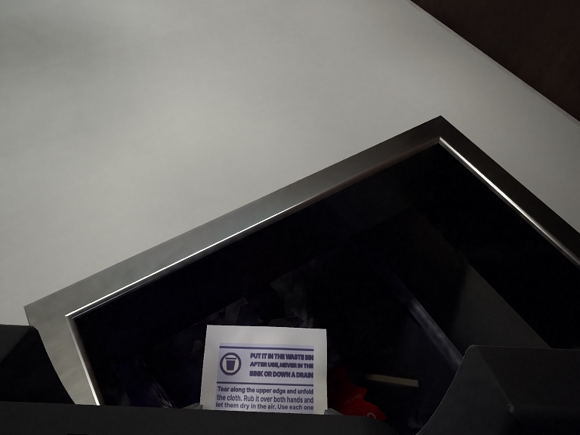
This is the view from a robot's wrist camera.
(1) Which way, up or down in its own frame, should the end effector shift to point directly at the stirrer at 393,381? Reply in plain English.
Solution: In gripper coordinates, pointing straight at the stirrer at 393,381 requires the gripper to move down.
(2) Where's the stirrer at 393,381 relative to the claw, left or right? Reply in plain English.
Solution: To line up with the stirrer at 393,381, the gripper must shift right.
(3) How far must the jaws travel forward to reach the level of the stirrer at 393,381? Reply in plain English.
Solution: The remaining forward travel before the fingers are even with the stirrer at 393,381 is 0.239m.
